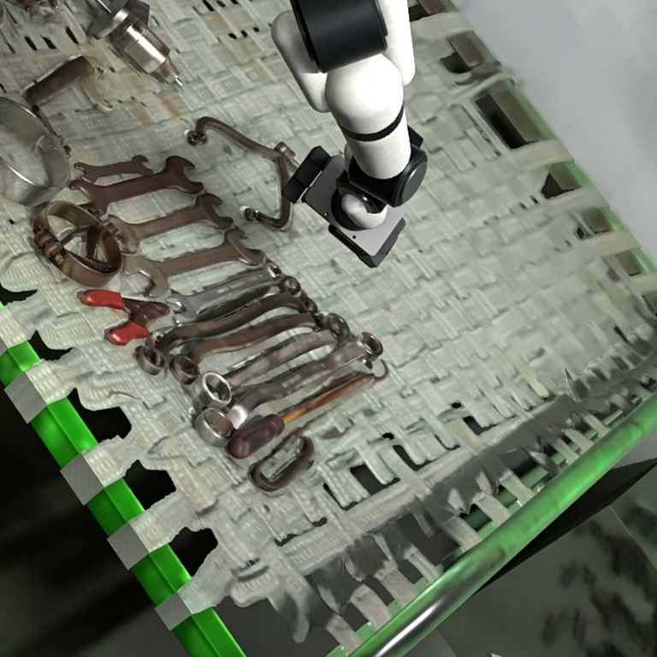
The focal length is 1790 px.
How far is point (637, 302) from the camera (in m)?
2.660
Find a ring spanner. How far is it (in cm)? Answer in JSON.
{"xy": [271, 329], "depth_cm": 205.0}
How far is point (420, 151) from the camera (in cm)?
176.1
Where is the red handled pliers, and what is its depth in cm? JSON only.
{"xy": [100, 298], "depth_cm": 188.7}
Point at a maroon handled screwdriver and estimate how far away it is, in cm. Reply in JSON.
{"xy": [258, 437], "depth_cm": 188.5}
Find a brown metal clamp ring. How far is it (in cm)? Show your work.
Location: (63, 259)
Edge pixels: (45, 207), (114, 276)
Size in pixels = √((114 − 45)² + (276 − 207)²) = 98 px
Real size ≈ 10.4 cm
Depth = focal length × real size ÷ size in pixels = 1790 × 10.4 ÷ 98 = 190.0 cm
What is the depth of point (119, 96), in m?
2.191
